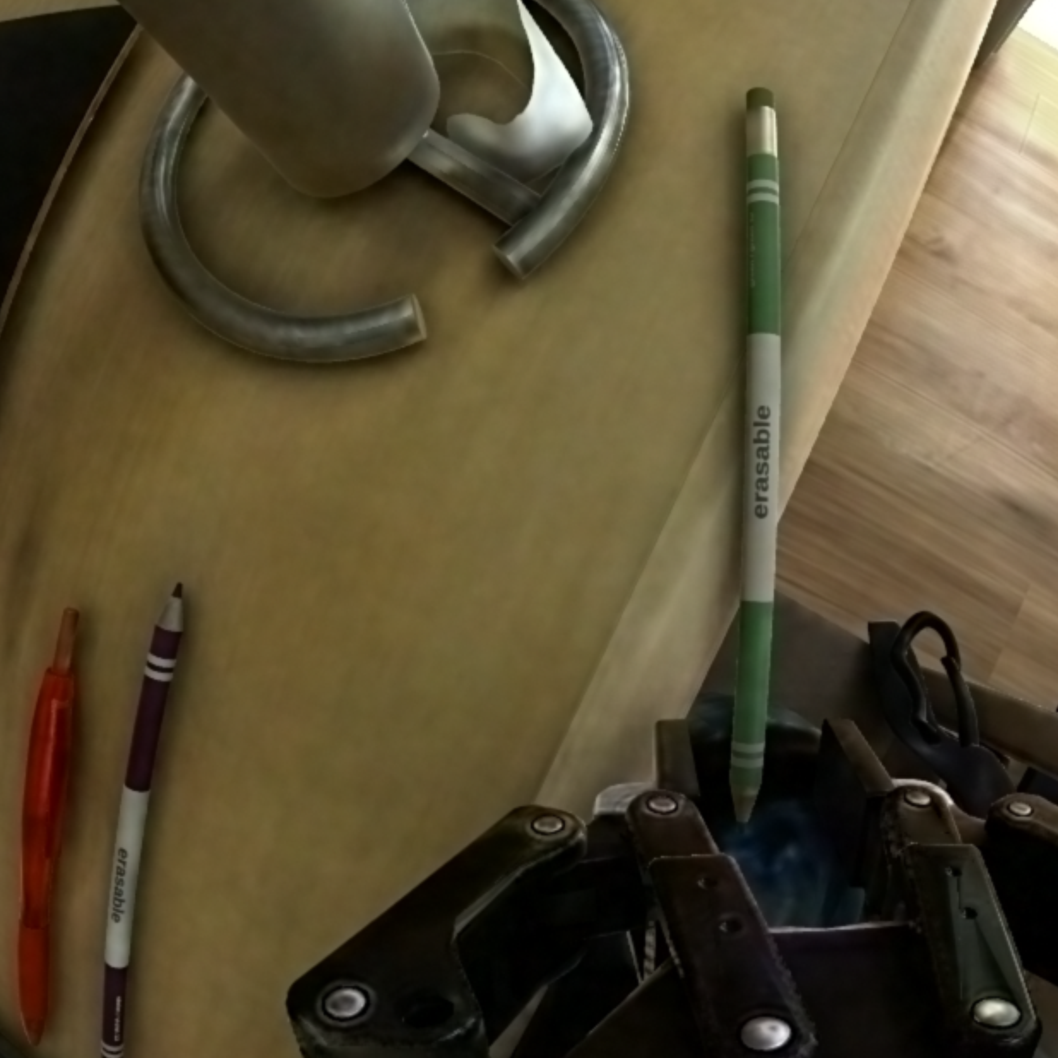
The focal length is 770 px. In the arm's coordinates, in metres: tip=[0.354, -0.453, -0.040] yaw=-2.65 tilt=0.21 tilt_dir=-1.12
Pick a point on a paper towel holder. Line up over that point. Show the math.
Paper towel holder: pixel (594, 41)
Spot straight below the gripper: (750, 749)
Gap right in the image ~ -0.038 m
Gap up in the image ~ 0.177 m
Image right, in the arm's axes = (cos(yaw), sin(yaw)) = (cos(-2.65), sin(-2.65)) = (-0.882, -0.472)
Image up, in the arm's axes = (-sin(yaw), cos(yaw)) = (0.472, -0.882)
Move = gap right * image right + gap up * image up = -0.038 * (-0.882, -0.472) + 0.177 * (0.472, -0.882) = (0.117, -0.138) m
Target = tip + move = (0.354, -0.453) + (0.117, -0.138) = (0.471, -0.591) m
Distance to move = sqrt(0.117**2 + (-0.138)**2) = 0.181 m
Lined up to begin with (within 0.02 m)? 0.181 >= 0.02, so no
